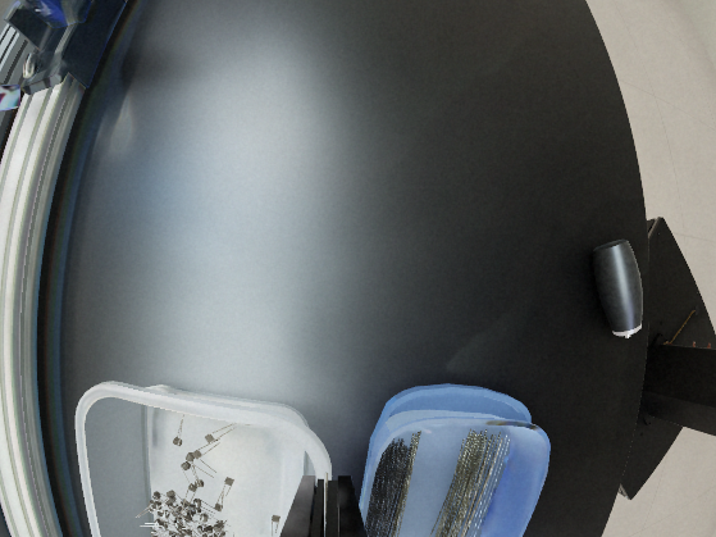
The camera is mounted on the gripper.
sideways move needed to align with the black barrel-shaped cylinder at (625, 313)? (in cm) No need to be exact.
15 to the right
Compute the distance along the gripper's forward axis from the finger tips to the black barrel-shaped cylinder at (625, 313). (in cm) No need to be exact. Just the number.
4
